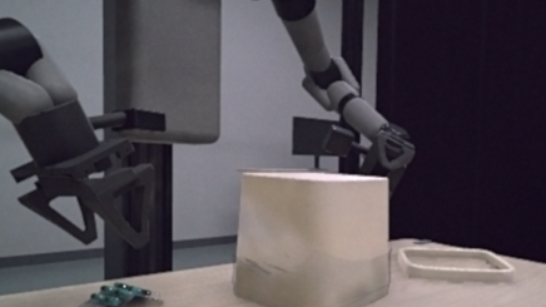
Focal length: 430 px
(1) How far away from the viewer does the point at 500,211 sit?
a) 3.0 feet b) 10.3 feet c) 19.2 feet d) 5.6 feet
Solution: d)
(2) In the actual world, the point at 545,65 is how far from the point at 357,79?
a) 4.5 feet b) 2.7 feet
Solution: b)
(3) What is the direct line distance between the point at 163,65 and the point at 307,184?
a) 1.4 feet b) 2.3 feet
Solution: a)
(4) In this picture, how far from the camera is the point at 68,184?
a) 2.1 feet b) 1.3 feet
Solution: b)
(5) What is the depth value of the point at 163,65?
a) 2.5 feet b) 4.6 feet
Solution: a)
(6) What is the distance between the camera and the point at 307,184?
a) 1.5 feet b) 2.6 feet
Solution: a)
